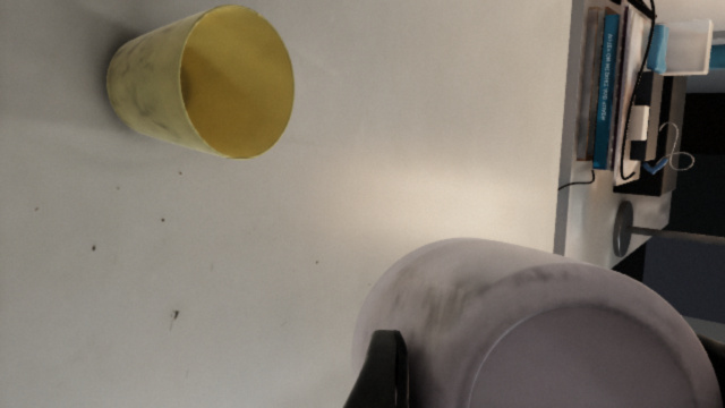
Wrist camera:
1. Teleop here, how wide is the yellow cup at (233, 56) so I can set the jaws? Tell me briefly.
The yellow cup at (233, 56) is approximately 9.7 cm in width.
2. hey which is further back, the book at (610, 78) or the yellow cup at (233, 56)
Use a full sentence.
Seen from the camera, of the book at (610, 78) and the yellow cup at (233, 56) the further one is the book.
